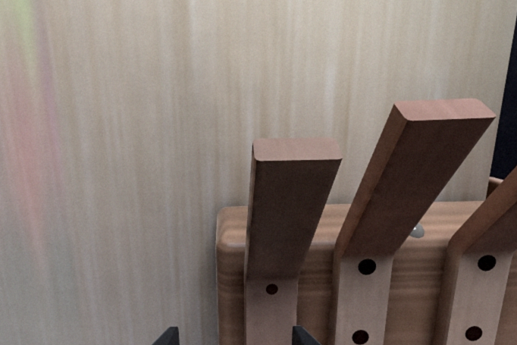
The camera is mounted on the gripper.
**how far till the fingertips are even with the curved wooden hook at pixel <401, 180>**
1.0 centimetres

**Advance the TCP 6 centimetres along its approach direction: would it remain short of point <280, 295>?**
no

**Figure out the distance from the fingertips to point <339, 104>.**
14.5 centimetres

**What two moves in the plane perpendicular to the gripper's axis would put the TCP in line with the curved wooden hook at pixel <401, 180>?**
right by 5.4 centimetres, then up by 5.3 centimetres

